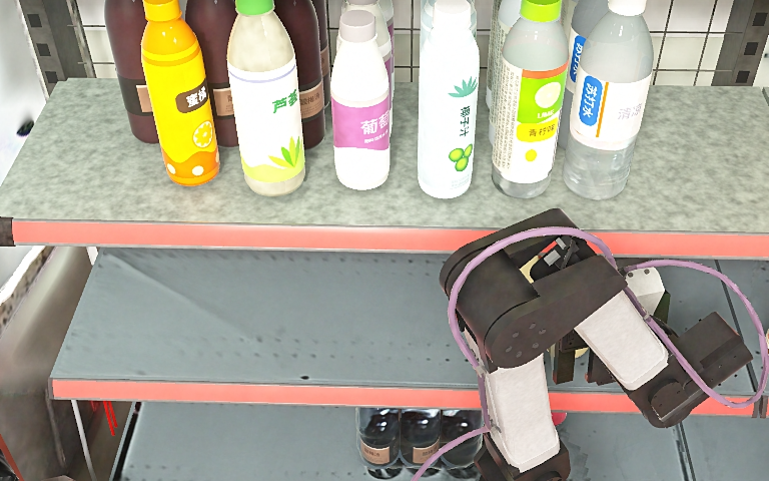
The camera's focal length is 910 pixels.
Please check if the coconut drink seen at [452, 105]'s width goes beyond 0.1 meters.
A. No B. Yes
A.
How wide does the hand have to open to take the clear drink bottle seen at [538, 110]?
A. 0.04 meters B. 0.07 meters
B.
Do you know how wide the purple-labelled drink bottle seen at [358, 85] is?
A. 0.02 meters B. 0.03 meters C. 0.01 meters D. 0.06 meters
D.
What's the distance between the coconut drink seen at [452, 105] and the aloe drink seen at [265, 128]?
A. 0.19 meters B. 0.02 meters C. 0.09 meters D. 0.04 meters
A.
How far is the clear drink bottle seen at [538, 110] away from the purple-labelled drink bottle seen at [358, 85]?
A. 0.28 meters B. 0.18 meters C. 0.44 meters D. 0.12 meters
B.
